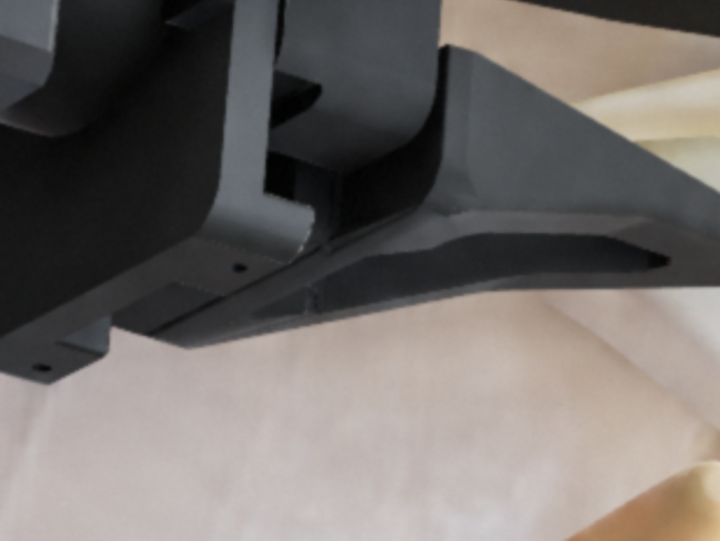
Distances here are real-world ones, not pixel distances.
A straight line from pixel (248, 371) to pixel (660, 248) would be 7.1 cm long.
Looking at pixel (248, 371) and pixel (366, 141), the one further back is pixel (248, 371).
distance from pixel (66, 257) to pixel (488, 388) is roughly 9.7 cm
The distance from the camera to pixel (660, 248) comes out to 60.7 cm.
The depth of pixel (385, 285) is 60.8 cm.
